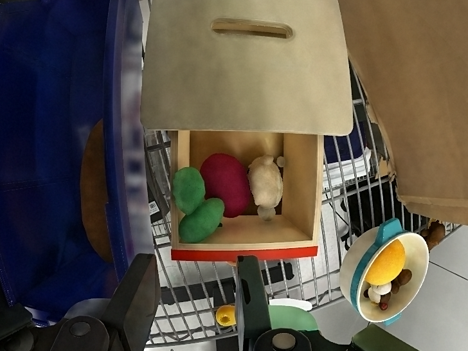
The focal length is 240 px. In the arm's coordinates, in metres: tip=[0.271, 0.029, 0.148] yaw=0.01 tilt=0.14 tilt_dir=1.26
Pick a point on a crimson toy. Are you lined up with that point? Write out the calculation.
Crimson toy: pixel (227, 182)
Going straight down, the gripper lands at: (203, 219)
Gap right in the picture ≈ 0.019 m
Gap up in the picture ≈ 0.025 m
Picture right, in the arm's axes = (cos(yaw), sin(yaw)) = (cos(0.01), sin(0.01)) = (1.000, 0.010)
Picture up, in the arm's axes = (-sin(yaw), cos(yaw)) = (-0.010, 1.000)
Move = gap right · picture right + gap up · picture up = 0.019 · (1.000, 0.010) + 0.025 · (-0.010, 1.000) = (0.019, 0.025) m
New position = tip + move = (0.271, 0.029) + (0.019, 0.025) = (0.290, 0.054) m
Length of the move = √(0.019² + 0.025²) = 0.031 m
Lined up (within 0.02 m)? 0.031 ≥ 0.02, so no
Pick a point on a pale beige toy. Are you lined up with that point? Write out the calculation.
Pale beige toy: pixel (268, 199)
Going straight down, the gripper lands at: (203, 219)
Gap right in the picture ≈ 0.057 m
Gap up in the picture ≈ 0.009 m
Picture right, in the arm's axes = (cos(yaw), sin(yaw)) = (cos(0.01), sin(0.01)) = (1.000, 0.010)
Picture up, in the arm's axes = (-sin(yaw), cos(yaw)) = (-0.010, 1.000)
Move = gap right · picture right + gap up · picture up = 0.057 · (1.000, 0.010) + 0.009 · (-0.010, 1.000) = (0.057, 0.010) m
New position = tip + move = (0.271, 0.029) + (0.057, 0.010) = (0.328, 0.039) m
Length of the move = √(0.057² + 0.010²) = 0.058 m
Lined up (within 0.02 m)? 0.058 ≥ 0.02, so no
